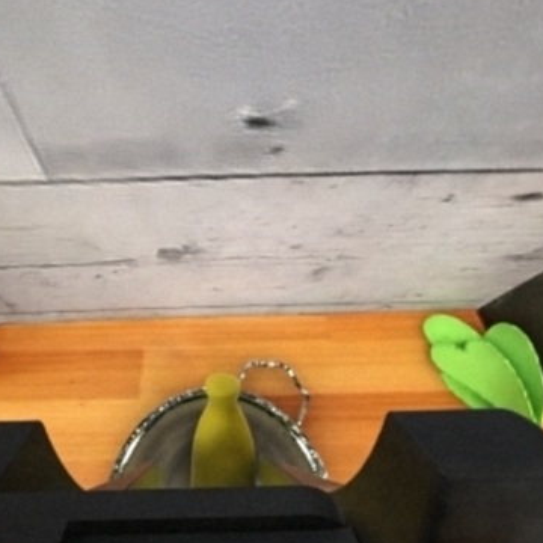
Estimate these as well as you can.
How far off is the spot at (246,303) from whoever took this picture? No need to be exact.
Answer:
19 centimetres
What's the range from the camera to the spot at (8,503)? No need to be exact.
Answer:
3 centimetres
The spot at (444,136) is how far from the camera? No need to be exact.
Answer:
11 centimetres
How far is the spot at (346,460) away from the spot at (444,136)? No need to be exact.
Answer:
16 centimetres
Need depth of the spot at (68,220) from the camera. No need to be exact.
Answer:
11 centimetres
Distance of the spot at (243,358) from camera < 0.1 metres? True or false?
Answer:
false
